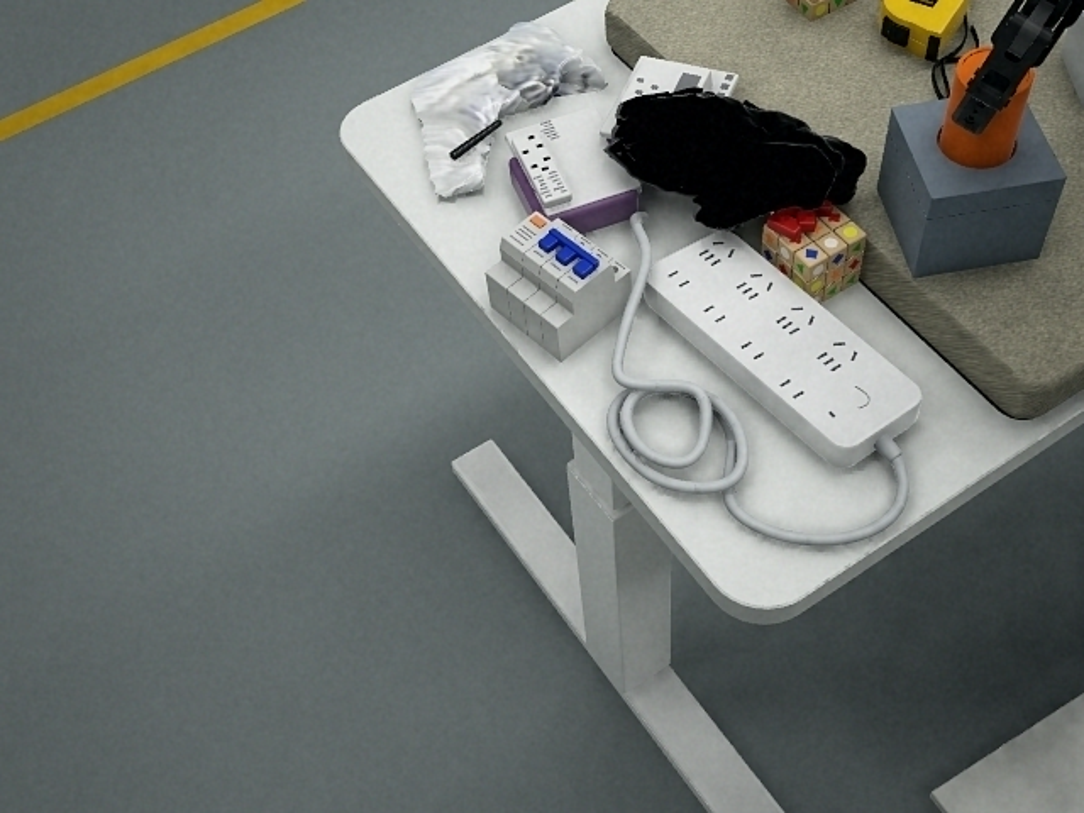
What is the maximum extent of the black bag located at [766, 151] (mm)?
It's 189 millimetres long.
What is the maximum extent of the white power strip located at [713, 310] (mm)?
It's 218 millimetres long.
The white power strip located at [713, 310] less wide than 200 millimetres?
yes
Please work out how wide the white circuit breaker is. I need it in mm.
100 millimetres or so.
